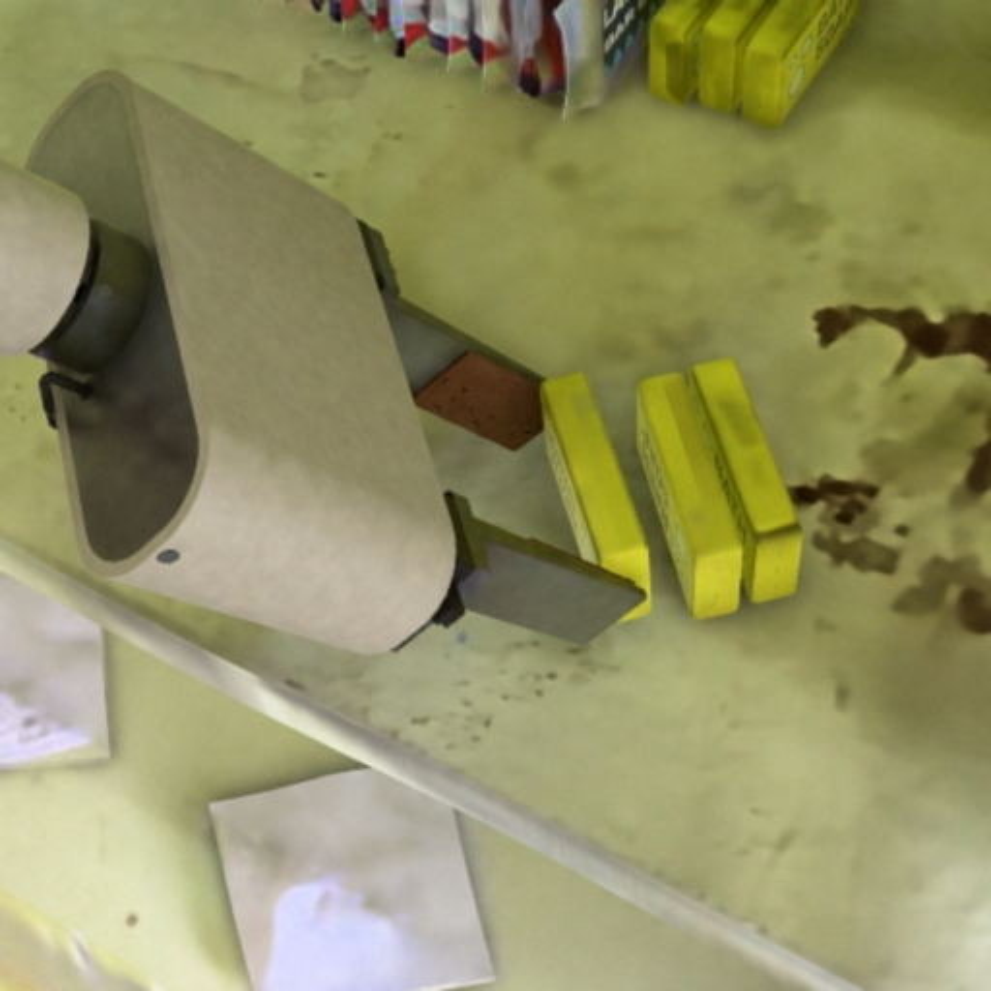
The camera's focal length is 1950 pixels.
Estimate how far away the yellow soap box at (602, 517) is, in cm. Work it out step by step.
Physical span ≈ 7.7 cm
Edges: (556, 377), (636, 617)
Span in pixels = √((636 − 556)² + (617 − 377)²) = 253 px
Depth = focal length × physical span / span in pixels = 1950 × 7.7 / 253 = 59.3 cm
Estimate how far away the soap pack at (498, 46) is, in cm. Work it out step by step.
Physical span ≈ 1.4 cm
Edges: (483, 46), (522, 46)
Span in pixels = 522 − 483 = 39 px
Depth = focal length × physical span / span in pixels = 1950 × 1.4 / 39 = 70.0 cm
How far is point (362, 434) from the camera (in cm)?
48.2
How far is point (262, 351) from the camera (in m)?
0.469
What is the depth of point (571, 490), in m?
0.580
